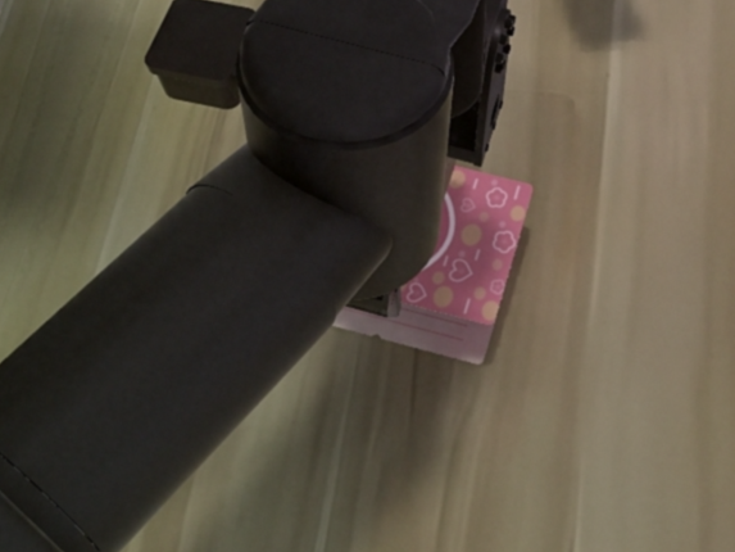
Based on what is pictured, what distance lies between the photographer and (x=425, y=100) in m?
0.40

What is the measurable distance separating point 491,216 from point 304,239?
0.29 meters

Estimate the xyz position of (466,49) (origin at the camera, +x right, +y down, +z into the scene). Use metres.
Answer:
(0.041, -0.093, 0.473)

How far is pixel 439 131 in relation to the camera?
0.42 m

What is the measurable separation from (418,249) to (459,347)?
0.795 feet

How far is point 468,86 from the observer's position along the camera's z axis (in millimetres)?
491

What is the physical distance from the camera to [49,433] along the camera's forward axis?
375 mm

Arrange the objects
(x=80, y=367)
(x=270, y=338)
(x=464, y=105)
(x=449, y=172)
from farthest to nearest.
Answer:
(x=449, y=172) → (x=464, y=105) → (x=270, y=338) → (x=80, y=367)

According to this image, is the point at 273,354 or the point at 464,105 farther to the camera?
the point at 464,105

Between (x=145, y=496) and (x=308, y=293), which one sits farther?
(x=308, y=293)

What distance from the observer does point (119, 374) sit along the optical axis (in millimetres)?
387

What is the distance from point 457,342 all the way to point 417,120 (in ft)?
1.06

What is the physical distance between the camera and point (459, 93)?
49.7 cm

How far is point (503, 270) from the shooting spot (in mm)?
676

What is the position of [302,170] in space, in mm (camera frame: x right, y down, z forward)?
(-23, -38, 414)

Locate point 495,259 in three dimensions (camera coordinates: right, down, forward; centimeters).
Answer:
(7.6, -1.0, 68.0)

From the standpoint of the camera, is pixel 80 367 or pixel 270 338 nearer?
pixel 80 367

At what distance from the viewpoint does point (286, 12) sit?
417mm

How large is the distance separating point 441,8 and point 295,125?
74 millimetres

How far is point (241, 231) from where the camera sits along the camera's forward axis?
414 mm

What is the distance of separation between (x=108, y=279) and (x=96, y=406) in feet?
0.17

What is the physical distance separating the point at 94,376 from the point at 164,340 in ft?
0.08

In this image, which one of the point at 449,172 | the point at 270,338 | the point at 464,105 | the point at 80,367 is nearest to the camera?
the point at 80,367
